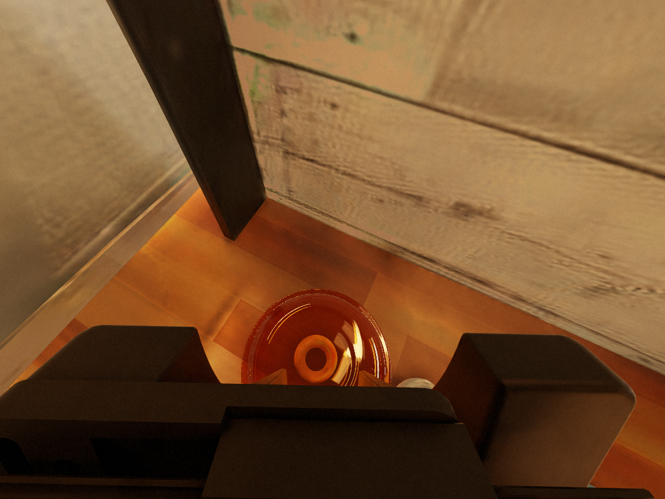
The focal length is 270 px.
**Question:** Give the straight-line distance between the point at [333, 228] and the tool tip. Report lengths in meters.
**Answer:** Around 0.103 m.

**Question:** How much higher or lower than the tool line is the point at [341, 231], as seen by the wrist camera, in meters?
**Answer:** Up: 0.044 m.

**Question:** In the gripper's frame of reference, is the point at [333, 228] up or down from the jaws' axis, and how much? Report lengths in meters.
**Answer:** Up: 0.046 m.

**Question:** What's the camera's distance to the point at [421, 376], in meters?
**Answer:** Around 0.161 m.

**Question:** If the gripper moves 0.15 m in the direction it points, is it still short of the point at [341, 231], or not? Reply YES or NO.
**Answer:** NO.

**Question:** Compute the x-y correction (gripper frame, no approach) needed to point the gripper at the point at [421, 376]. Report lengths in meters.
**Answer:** Right: 0.058 m, then down: 0.015 m.

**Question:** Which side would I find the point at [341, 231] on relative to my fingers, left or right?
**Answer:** Right.

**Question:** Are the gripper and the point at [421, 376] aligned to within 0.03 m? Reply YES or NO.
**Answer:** NO.

